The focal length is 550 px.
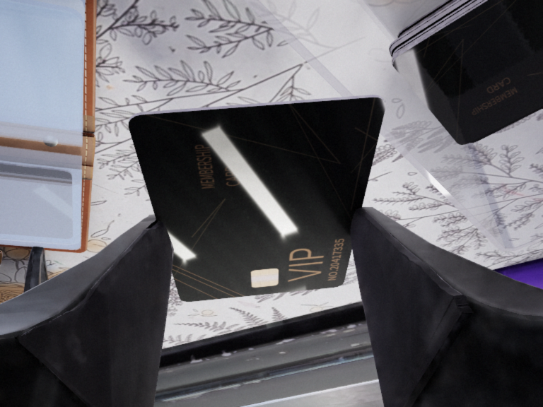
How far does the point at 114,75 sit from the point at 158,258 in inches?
3.63

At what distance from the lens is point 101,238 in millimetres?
282

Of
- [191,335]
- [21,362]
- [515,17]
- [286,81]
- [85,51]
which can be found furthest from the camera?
[191,335]

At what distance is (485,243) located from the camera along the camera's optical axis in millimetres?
316

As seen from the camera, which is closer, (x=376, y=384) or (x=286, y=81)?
(x=286, y=81)

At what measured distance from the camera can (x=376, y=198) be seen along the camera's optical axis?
0.272 m

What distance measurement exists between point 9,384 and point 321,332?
352 mm

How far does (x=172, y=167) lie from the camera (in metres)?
0.124

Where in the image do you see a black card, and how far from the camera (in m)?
(295,190), 0.136 m

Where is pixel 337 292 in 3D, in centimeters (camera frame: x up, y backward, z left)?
(-5.8, -35.3, -4.3)

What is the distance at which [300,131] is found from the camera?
0.390 feet

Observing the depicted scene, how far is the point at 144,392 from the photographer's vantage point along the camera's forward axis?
121mm

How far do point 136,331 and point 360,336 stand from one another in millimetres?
322

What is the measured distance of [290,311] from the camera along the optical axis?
37.0 centimetres

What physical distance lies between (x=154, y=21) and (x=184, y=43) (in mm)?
13

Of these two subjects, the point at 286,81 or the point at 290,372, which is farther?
the point at 290,372

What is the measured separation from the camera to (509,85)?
179mm

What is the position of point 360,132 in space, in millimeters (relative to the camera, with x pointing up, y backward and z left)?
(16, -121, -20)
